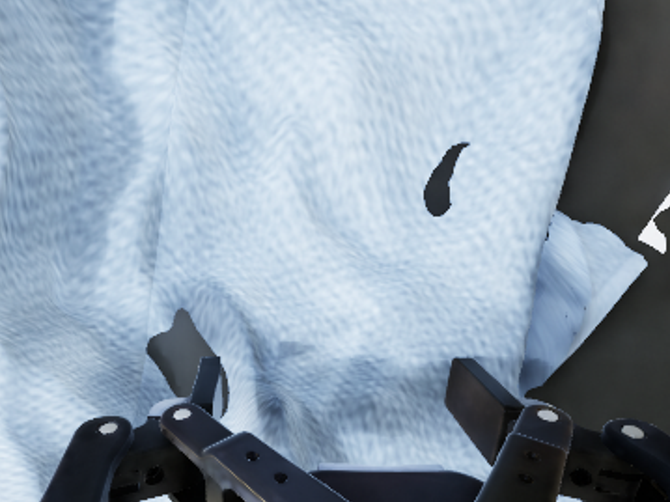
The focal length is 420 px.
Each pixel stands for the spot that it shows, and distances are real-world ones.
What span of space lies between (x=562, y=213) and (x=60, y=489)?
18.1cm

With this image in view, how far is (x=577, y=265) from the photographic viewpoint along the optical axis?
165 mm

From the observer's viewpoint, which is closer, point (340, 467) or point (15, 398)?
point (340, 467)

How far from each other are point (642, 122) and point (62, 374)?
0.233 m

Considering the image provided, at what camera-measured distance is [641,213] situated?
0.569 ft

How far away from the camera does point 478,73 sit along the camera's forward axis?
0.166 metres

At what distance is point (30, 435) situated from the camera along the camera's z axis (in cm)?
15.6

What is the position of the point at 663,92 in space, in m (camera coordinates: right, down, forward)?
(0.100, -0.046, 0.167)

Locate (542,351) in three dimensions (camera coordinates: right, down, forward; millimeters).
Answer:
(75, 41, 170)

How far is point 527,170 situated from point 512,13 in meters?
0.049

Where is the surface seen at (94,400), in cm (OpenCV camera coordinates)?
(-10.9, 6.7, 16.2)

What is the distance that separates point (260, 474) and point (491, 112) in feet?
0.471

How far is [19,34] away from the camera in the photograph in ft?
0.423

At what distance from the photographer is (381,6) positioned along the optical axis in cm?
15.2

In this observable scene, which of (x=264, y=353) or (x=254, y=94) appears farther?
(x=264, y=353)

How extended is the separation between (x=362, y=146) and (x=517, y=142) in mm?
53

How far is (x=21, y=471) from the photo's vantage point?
0.156m

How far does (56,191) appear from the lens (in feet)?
0.482

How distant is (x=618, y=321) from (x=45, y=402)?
9.24 inches

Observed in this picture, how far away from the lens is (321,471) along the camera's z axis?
0.292 ft
